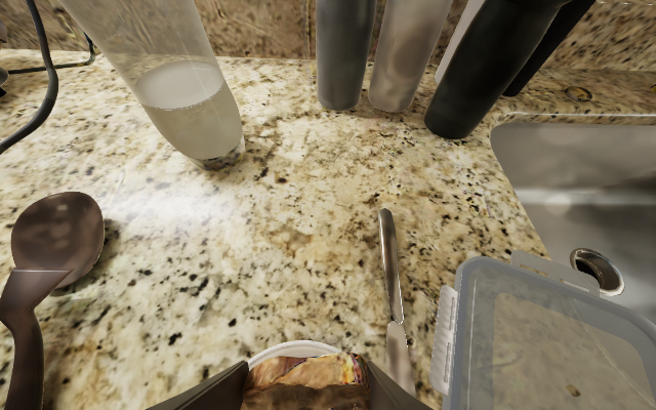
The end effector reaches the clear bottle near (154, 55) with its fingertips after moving 11.2 cm to the left, 15.6 cm up and 10.6 cm forward.
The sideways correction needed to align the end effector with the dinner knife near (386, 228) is 7.3 cm to the right.
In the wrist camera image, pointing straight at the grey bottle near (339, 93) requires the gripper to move up.
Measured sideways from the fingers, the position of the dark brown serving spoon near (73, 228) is 24.3 cm to the left.
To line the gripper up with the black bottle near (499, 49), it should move 17.9 cm to the right and 18.1 cm up.
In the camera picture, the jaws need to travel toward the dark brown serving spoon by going up.
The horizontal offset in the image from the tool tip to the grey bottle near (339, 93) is 2.7 cm to the right.
